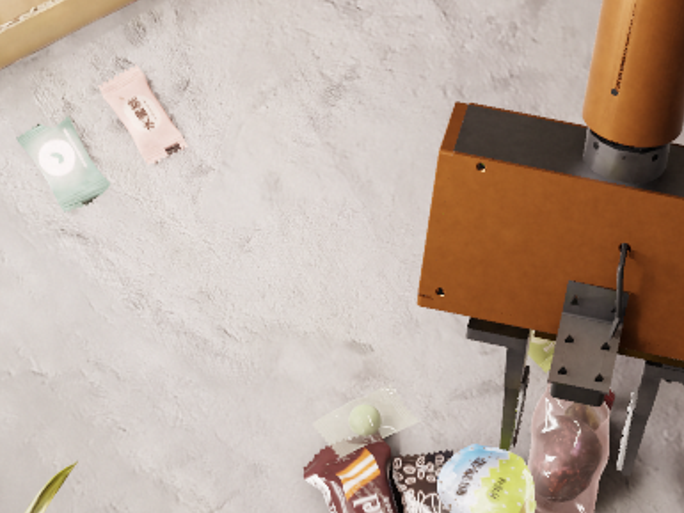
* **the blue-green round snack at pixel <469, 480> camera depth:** 1.20 meters
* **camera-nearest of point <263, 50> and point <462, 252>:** point <462, 252>
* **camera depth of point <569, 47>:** 1.32 meters
